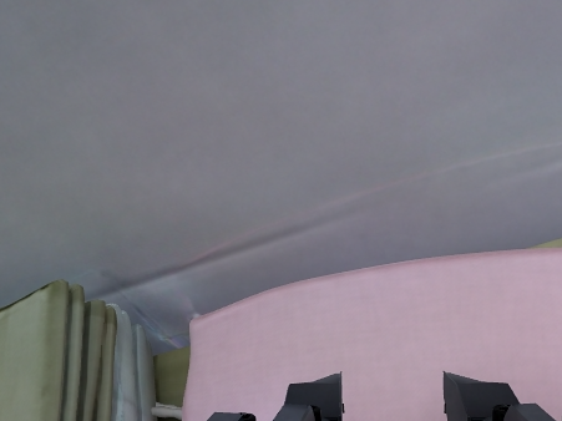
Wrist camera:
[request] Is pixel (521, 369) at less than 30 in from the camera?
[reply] Yes.
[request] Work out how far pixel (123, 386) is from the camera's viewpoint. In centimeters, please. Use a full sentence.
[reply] The estimated depth of pixel (123, 386) from the camera is 35.7 cm.
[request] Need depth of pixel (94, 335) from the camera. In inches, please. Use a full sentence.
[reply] Pixel (94, 335) appears at a camera distance of 13.4 in.
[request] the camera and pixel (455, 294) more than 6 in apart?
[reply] Yes.
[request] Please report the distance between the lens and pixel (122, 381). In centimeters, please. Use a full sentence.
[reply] The z-distance from the camera to pixel (122, 381) is 35.7 cm.
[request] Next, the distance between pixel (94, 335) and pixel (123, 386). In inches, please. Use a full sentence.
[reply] A straight line from pixel (94, 335) to pixel (123, 386) would be 1.2 in long.
